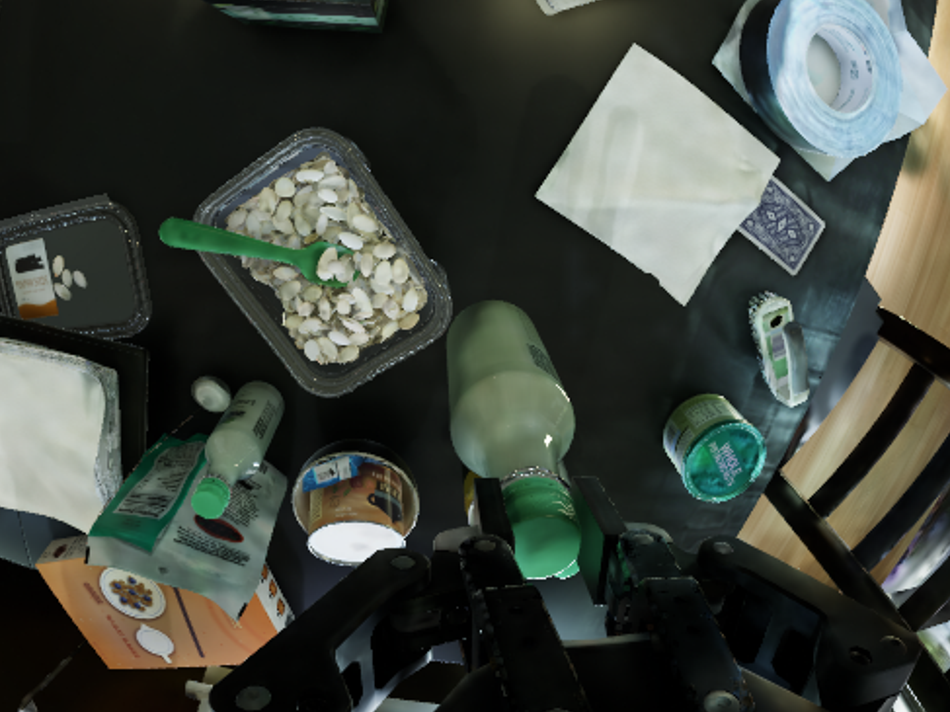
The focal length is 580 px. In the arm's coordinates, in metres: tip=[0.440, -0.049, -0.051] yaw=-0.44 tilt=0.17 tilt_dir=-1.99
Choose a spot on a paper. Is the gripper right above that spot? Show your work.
Paper: pixel (660, 209)
Spot straight below the gripper: (529, 492)
Gap right in the picture ≈ 0.165 m
Gap up in the picture ≈ 0.048 m
Picture right, in the arm's axes = (cos(yaw), sin(yaw)) = (cos(-0.44), sin(-0.44)) = (0.905, -0.426)
Picture up, in the arm's axes = (-sin(yaw), cos(yaw)) = (0.426, 0.905)
Move = gap right · picture right + gap up · picture up = 0.165 · (0.905, -0.426) + 0.048 · (0.426, 0.905) = (0.170, -0.027) m
Goal = tip + move = (0.440, -0.049) + (0.170, -0.027) = (0.610, -0.076) m
Length of the move = √(0.170² + (-0.027)²) = 0.172 m
Lined up (within 0.02 m)? 0.172 ≥ 0.02, so no
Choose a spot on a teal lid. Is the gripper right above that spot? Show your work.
Teal lid: pixel (730, 445)
Spot straight below the gripper: (529, 492)
Gap right in the picture ≈ 0.244 m
Gap up in the picture ≈ -0.150 m (measured in the arm's xy plane; from this camera angle, the point appears above the landing spot)
Picture right, in the arm's axes = (cos(yaw), sin(yaw)) = (cos(-0.44), sin(-0.44)) = (0.905, -0.426)
Picture up, in the arm's axes = (-sin(yaw), cos(yaw)) = (0.426, 0.905)
Move = gap right · picture right + gap up · picture up = 0.244 · (0.905, -0.426) + (-0.150) · (0.426, 0.905) = (0.157, -0.240) m
Goal = tip + move = (0.440, -0.049) + (0.157, -0.240) = (0.597, -0.289) m
Length of the move = √(0.157² + (-0.240)²) = 0.287 m
Lined up (within 0.02 m)? 0.287 ≥ 0.02, so no
